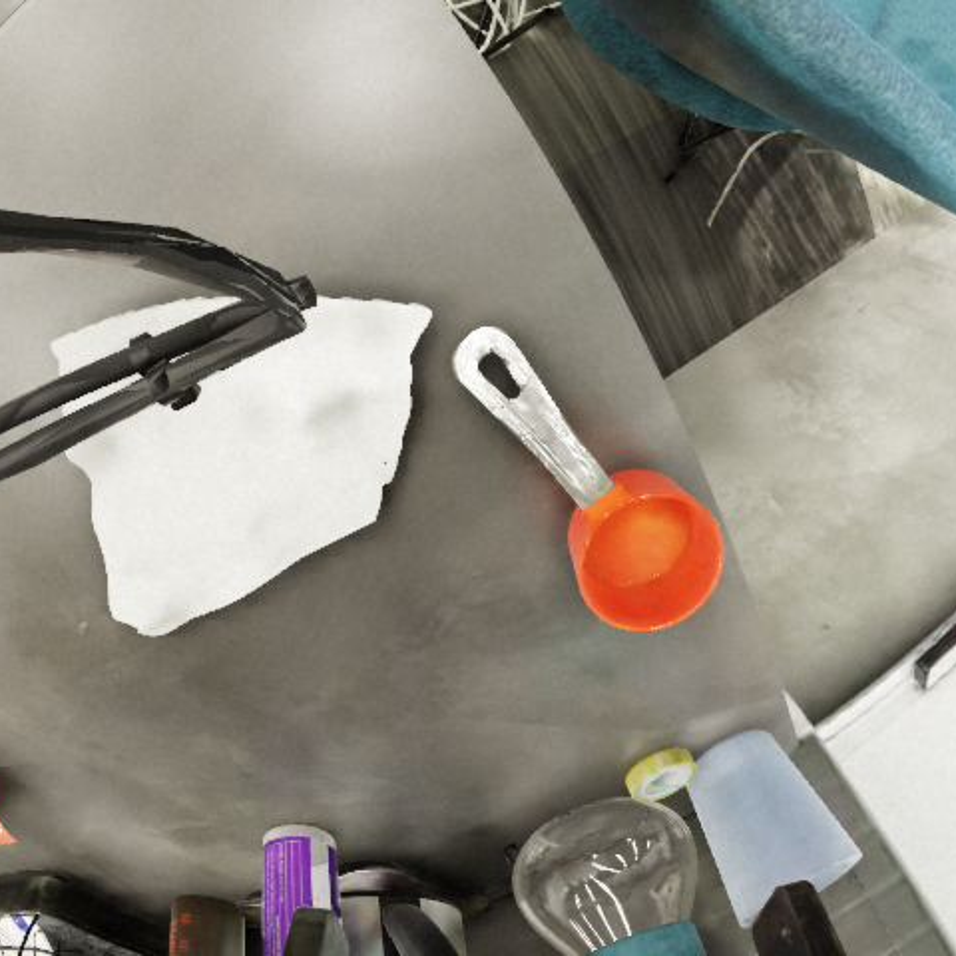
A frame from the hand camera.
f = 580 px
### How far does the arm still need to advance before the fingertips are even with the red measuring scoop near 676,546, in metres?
0.134 metres

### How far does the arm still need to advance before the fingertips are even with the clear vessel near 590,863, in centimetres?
13.6 centimetres

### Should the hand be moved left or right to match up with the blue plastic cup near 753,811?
Right

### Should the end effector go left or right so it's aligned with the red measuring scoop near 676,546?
Right

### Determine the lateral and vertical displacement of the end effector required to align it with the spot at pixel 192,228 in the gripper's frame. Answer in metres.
Left by 0.102 metres, then up by 0.134 metres

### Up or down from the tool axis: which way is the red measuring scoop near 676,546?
Up

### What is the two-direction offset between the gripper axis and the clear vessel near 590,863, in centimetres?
Right by 4.8 centimetres, then down by 20.5 centimetres

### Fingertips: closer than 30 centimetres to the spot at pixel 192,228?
Yes

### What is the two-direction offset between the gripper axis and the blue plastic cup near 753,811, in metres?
Right by 0.149 metres, then down by 0.175 metres

